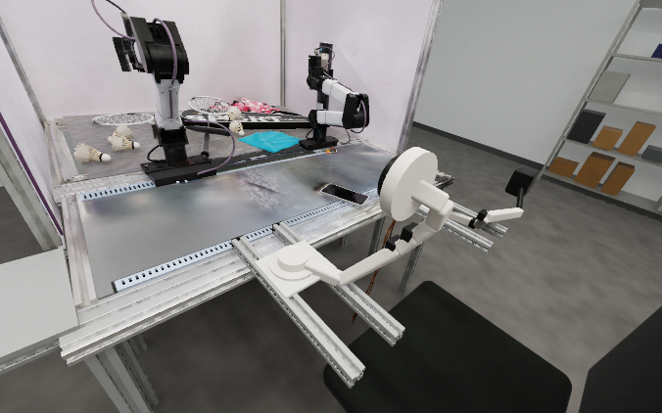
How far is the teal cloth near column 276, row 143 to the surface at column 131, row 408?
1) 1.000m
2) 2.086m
1
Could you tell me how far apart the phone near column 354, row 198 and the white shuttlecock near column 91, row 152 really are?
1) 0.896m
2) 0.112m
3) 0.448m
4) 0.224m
1
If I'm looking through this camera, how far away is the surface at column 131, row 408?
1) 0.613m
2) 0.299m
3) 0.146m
1
